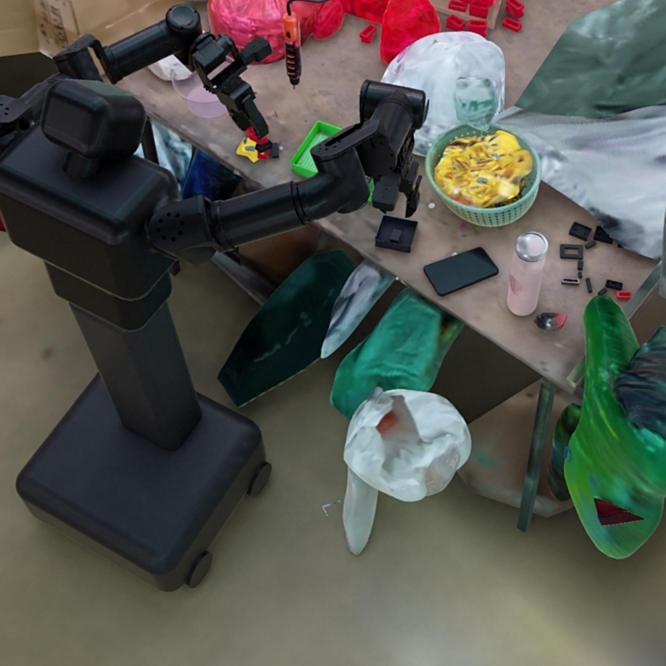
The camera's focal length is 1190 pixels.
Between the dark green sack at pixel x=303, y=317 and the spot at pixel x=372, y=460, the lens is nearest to the spot at pixel x=372, y=460.
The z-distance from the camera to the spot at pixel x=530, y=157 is 2.64 m.
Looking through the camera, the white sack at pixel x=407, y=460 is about 2.57 m away.
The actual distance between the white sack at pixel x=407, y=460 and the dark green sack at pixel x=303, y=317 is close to 0.71 m.
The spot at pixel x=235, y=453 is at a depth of 2.93 m.
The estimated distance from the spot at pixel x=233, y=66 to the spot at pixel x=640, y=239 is 0.97 m.
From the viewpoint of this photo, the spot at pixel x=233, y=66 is 2.67 m away.
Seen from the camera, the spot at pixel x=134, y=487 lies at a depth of 2.89 m.
